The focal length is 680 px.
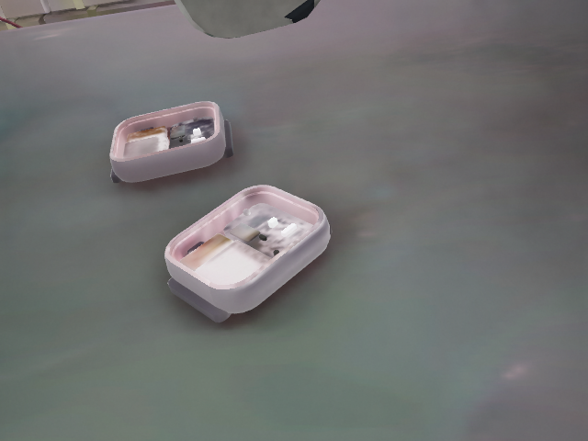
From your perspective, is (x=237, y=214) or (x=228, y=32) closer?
(x=228, y=32)

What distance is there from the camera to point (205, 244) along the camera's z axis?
0.21m

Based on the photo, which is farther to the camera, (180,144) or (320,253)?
(180,144)

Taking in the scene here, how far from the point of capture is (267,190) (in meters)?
0.23

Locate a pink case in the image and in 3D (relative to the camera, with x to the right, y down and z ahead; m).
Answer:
(165, 143), at (-0.051, -0.031, 0.272)

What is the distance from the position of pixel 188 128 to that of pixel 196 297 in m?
0.10

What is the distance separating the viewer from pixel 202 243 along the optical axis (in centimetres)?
21.6

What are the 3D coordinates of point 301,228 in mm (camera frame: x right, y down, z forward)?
(2, 2, 214)

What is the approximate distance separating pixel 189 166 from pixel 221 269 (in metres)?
0.07

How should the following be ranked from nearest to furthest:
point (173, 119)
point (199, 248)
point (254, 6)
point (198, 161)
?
point (254, 6), point (199, 248), point (198, 161), point (173, 119)

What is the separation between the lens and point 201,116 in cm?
28.8

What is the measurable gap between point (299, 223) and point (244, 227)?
1.8 cm

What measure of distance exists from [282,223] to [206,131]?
0.251ft

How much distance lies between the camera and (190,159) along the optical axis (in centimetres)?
26.0

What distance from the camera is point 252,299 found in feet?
0.63

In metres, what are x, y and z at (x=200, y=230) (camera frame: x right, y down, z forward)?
(-0.030, 0.003, 0.218)

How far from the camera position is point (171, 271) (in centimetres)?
20.7

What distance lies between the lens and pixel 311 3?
0.20 m
